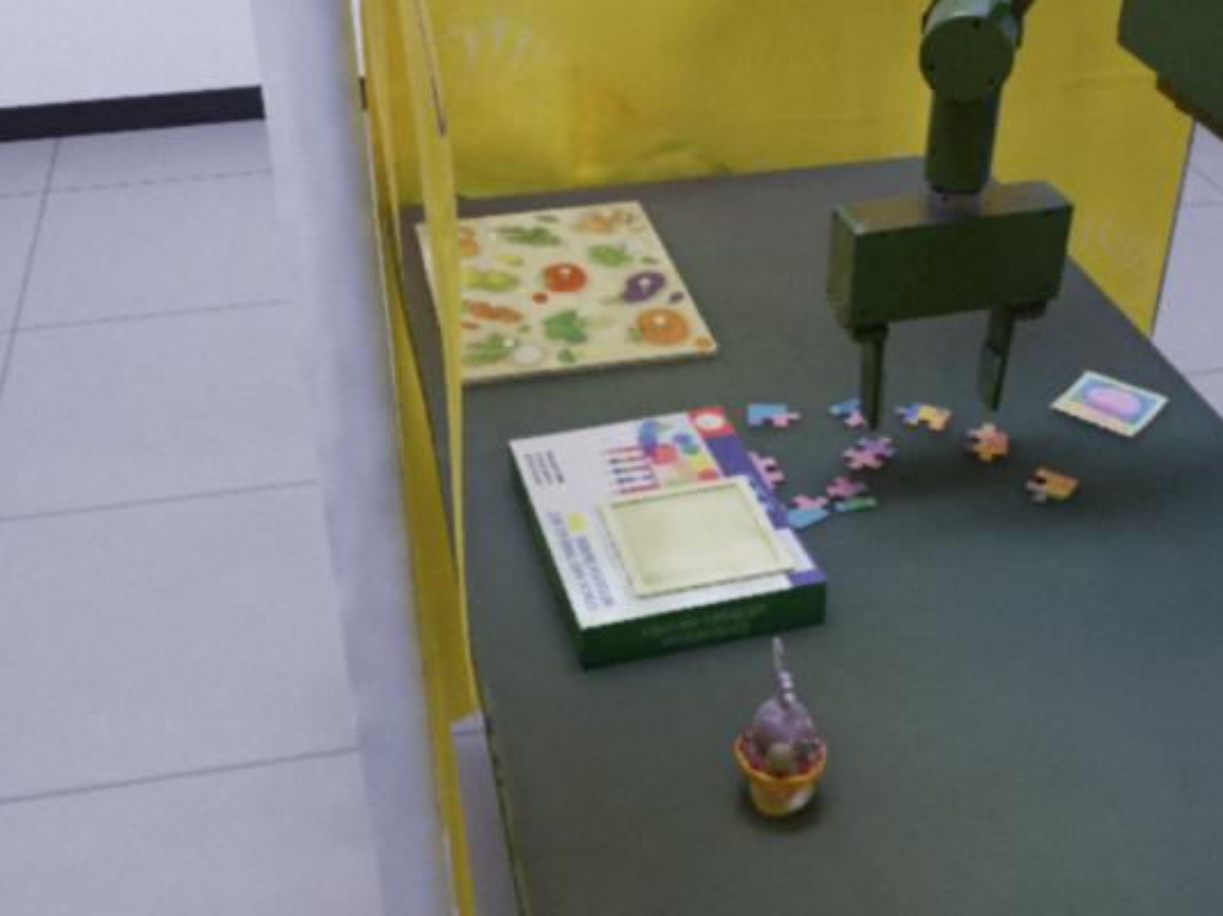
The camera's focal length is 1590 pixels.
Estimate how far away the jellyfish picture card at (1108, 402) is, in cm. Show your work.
True size ≈ 6.7 cm
Edge pixels: (1069, 389), (1150, 417)
Size in the image = √((1150 - 1069)² + (417 - 389)²) = 86 px
Depth = focal length × true size / size in the image = 1590 × 6.7 / 86 = 123.9 cm
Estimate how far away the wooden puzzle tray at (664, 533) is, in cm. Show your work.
True size ≈ 10.9 cm
Edge pixels: (614, 550), (770, 522)
Size in the image = √((770 - 614)² + (550 - 522)²) = 158 px
Depth = focal length × true size / size in the image = 1590 × 10.9 / 158 = 109.7 cm
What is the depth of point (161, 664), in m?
2.138
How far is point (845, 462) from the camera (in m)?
1.207
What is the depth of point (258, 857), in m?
1.858
